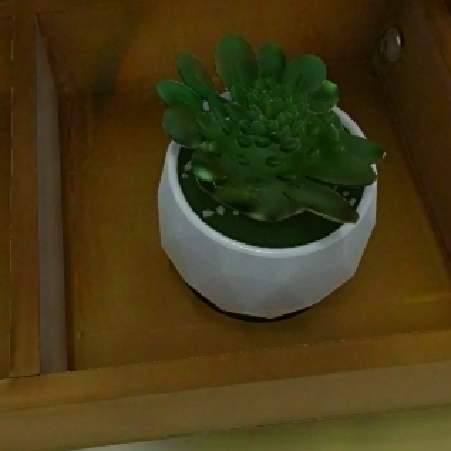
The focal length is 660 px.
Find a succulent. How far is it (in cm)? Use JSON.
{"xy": [238, 239], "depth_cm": 16.1}
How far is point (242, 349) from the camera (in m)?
0.193
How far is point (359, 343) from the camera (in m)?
0.150
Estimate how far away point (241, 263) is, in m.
0.161
